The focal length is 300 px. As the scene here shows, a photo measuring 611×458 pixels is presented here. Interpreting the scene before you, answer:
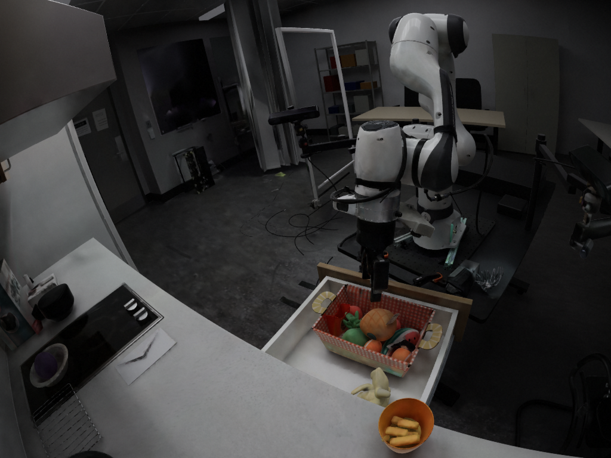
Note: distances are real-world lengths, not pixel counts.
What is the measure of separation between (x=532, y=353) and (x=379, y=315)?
126.5 centimetres

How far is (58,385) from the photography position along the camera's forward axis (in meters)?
0.506

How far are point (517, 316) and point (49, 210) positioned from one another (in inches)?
105.94

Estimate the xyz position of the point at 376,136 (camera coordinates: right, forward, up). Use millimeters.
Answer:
(119, 472, 156)

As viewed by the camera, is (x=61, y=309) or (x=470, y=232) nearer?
(x=61, y=309)

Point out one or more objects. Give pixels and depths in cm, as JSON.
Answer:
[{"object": "red checkered basket", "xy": [361, 298], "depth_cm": 79.1}, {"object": "pineapple plushie", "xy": [382, 322], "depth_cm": 65.3}, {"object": "white envelope", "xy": [136, 369], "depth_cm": 56.3}]

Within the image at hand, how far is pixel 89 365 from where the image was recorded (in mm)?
571

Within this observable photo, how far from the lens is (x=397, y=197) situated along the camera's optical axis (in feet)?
1.691

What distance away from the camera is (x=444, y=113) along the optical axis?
49.4cm

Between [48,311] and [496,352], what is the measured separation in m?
2.002

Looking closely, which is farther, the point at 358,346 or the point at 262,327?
the point at 262,327

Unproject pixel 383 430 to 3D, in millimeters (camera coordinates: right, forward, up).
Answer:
(117, 361, -301)

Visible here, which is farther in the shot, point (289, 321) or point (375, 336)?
point (289, 321)

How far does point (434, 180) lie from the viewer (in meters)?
0.501

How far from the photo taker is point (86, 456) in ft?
1.113

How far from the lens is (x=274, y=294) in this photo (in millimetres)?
2048

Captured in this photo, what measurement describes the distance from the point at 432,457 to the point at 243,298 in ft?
6.071

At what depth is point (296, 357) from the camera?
2.428 feet
